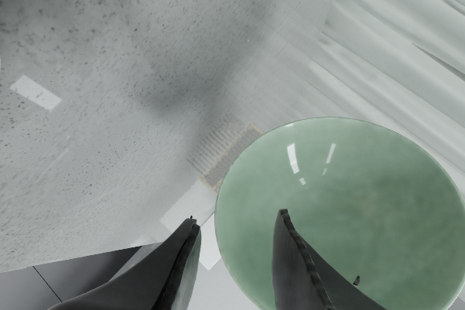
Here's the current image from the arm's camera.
In the gripper's forward direction, the gap from the tips to the surface at (58, 1) measures 8.0 cm.
Depth aside, aligning with the surface at (58, 1) needs a move of 10.1 cm left and 9.9 cm up.
From the fingertips, the distance to the surface at (240, 278) comes to 13.1 cm.
In the plane normal to the approach direction, the tool must move to align with the surface at (343, 119) by 9.9 cm right and 1.3 cm up.
The distance from the camera to the surface at (343, 119) comes out to 29.3 cm.
